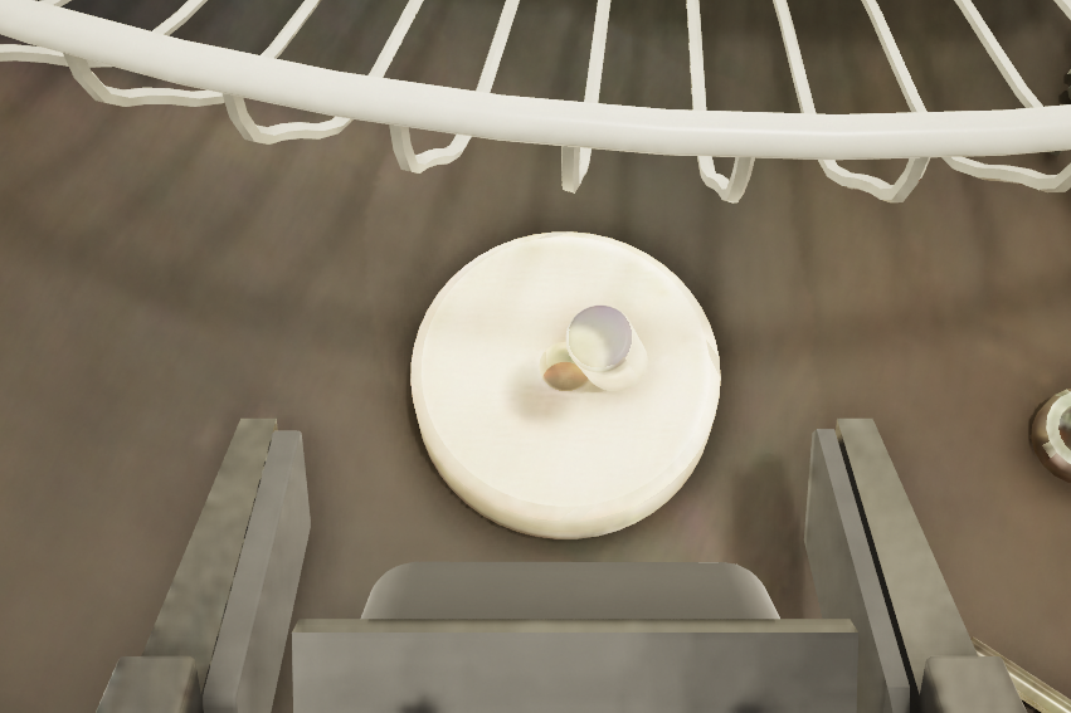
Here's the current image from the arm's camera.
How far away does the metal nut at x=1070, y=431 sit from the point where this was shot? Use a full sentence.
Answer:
The range from the camera to the metal nut at x=1070, y=431 is 20.4 cm.
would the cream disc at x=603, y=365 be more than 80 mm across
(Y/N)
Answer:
N
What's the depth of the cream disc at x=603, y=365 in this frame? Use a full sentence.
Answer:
The z-distance from the camera to the cream disc at x=603, y=365 is 17.9 cm.
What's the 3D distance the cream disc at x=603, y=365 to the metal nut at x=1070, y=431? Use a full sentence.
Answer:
Between the cream disc at x=603, y=365 and the metal nut at x=1070, y=431, the distance is 7.1 cm.
